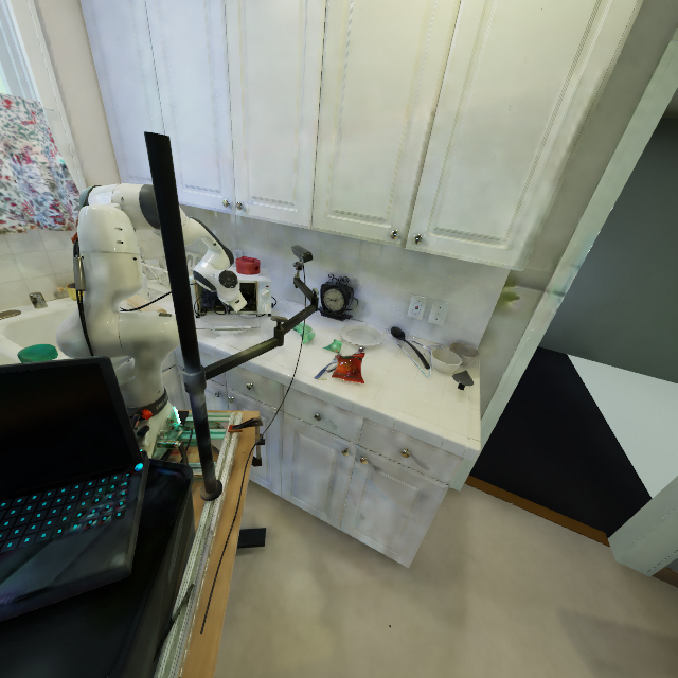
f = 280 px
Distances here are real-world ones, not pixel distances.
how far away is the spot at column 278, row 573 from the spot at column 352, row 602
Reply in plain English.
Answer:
It's about 346 millimetres.
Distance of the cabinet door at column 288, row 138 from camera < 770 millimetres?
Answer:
No
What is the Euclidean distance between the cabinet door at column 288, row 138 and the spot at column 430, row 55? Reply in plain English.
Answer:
500 millimetres or so.
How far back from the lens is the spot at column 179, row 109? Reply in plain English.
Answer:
Roughly 1141 millimetres from the viewpoint.
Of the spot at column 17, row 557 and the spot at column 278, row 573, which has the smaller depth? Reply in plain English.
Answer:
The spot at column 17, row 557 is closer to the camera.
